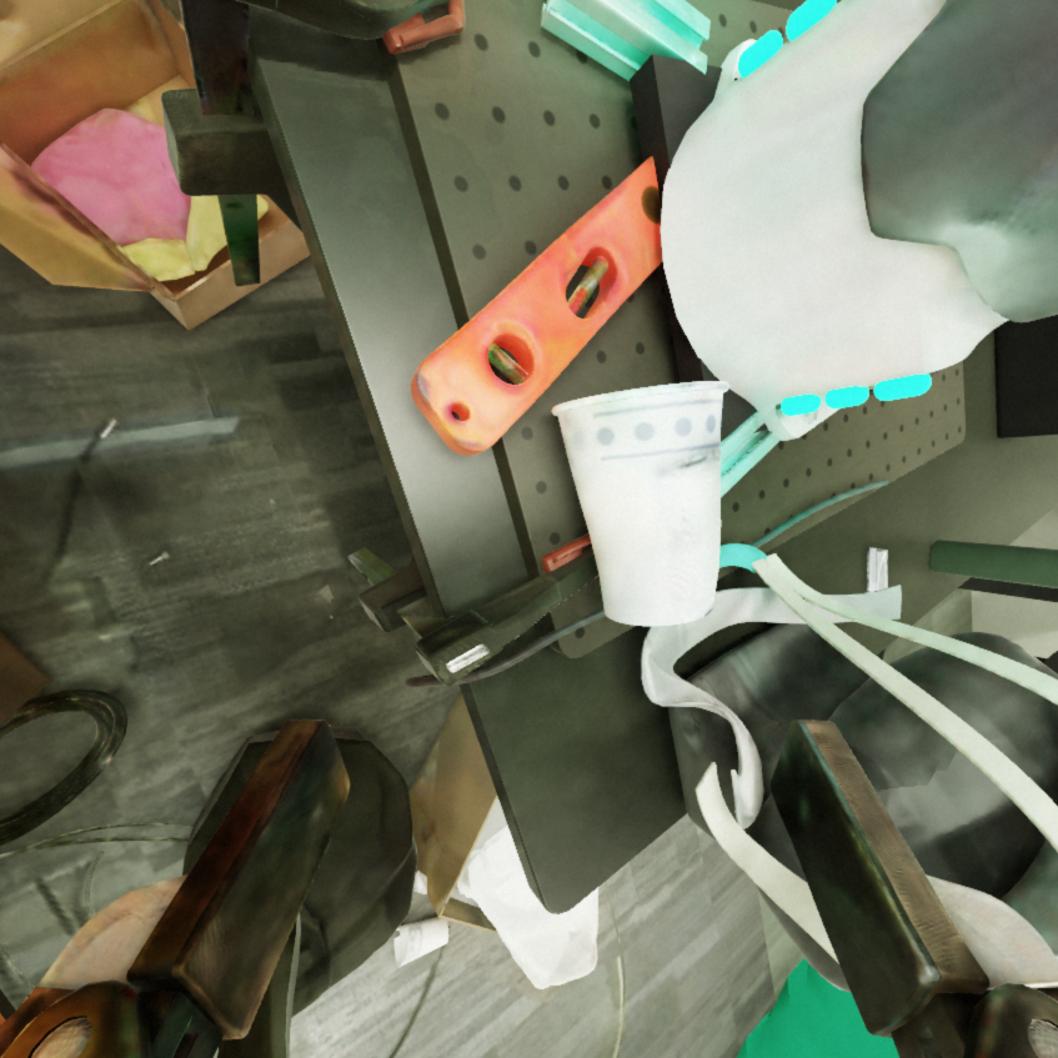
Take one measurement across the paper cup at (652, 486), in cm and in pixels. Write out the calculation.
Physical size ~ 9.4 cm
Edge pixels: (638, 388), (672, 624)
Size in pixels = sqrt((672 - 638)**2 + (624 - 388)**2) = 238 px
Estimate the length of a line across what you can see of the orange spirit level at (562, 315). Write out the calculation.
Physical size ~ 3.9 cm
Edge pixels: (522, 271), (587, 342)
Size in pixels = sqrt((587 - 522)**2 + (342 - 271)**2) = 96 px
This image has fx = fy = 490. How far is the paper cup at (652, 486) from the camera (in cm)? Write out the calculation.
Distance = focal length * physical size / size in pixels = 490 * 9.4 / 238 = 19.4 cm
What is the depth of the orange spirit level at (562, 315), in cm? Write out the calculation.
Distance = focal length * physical size / size in pixels = 490 * 3.9 / 96 = 19.9 cm
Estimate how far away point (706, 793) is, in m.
0.203
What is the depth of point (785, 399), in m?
0.248
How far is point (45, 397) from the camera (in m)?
0.690
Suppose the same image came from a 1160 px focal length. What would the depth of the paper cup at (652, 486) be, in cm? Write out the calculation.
Distance = focal length * physical size / size in pixels = 1160 * 9.4 / 238 = 45.8 cm
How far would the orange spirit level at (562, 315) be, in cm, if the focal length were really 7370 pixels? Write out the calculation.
Distance = focal length * physical size / size in pixels = 7370 * 3.9 / 96 = 299.4 cm
